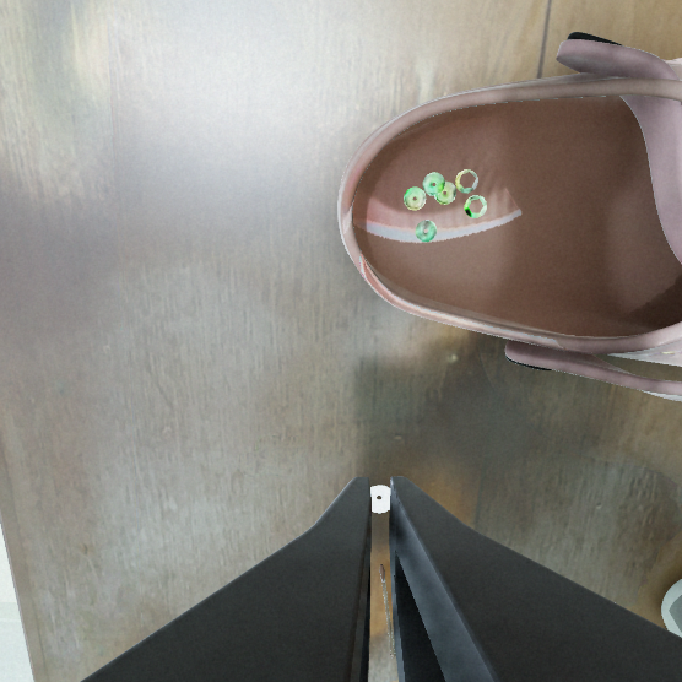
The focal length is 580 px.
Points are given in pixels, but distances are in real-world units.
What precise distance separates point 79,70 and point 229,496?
14.1 centimetres

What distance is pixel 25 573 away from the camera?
0.223 m

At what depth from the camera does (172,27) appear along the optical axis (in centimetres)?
16.1

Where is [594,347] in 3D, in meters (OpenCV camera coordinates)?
(0.059, 0.002, 0.133)

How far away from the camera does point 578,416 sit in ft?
0.622

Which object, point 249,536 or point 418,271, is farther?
point 249,536

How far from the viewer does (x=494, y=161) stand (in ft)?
0.498

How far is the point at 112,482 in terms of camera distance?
0.208 metres

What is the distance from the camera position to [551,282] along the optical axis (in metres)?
0.161

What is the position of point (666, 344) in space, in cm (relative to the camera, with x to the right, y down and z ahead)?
(7.1, 0.1, 12.3)

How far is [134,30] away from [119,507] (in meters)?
0.155

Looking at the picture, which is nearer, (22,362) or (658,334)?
(658,334)

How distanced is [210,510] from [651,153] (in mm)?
176

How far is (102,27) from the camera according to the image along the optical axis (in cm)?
16.2

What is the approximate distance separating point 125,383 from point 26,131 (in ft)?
0.264

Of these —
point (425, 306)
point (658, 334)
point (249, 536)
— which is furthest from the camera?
point (249, 536)

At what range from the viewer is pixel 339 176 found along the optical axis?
0.170 m
